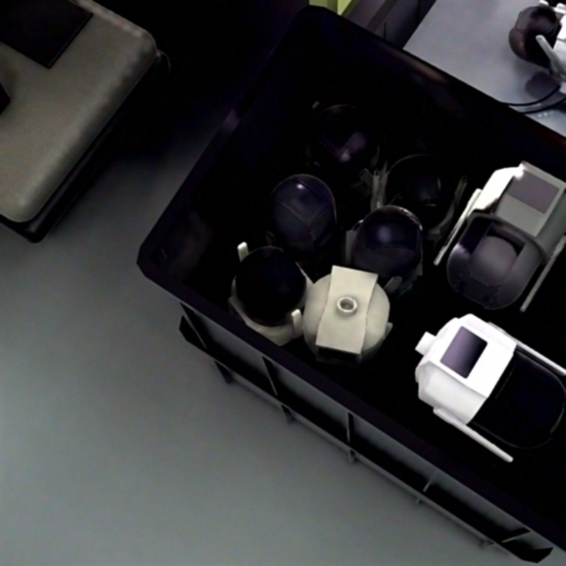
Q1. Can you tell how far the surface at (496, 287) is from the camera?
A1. 1.29m

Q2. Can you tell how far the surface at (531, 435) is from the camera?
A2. 1.23m

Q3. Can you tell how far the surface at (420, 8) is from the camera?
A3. 1.97m

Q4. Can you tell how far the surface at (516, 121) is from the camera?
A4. 1.36m

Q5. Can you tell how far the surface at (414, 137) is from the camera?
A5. 1.56m

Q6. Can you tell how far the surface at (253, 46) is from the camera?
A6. 2.12m

